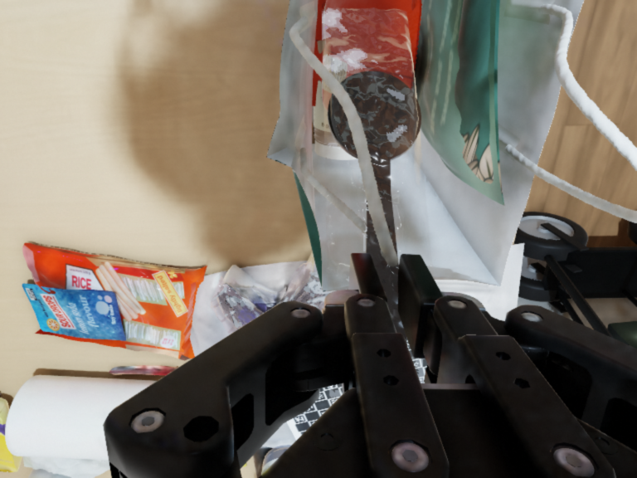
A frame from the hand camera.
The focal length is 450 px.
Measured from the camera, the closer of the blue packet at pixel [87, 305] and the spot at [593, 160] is the blue packet at pixel [87, 305].
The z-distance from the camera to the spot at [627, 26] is 114.6 centimeters.
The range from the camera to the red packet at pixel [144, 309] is 55.9 centimeters.
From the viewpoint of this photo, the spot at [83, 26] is 43.5 centimeters away.
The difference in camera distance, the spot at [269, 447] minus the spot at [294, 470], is 63.3 centimeters.
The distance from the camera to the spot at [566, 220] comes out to 132.7 centimeters.
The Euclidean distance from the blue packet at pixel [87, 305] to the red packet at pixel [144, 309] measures 7.2 centimeters.
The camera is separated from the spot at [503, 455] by 7.8 centimeters.
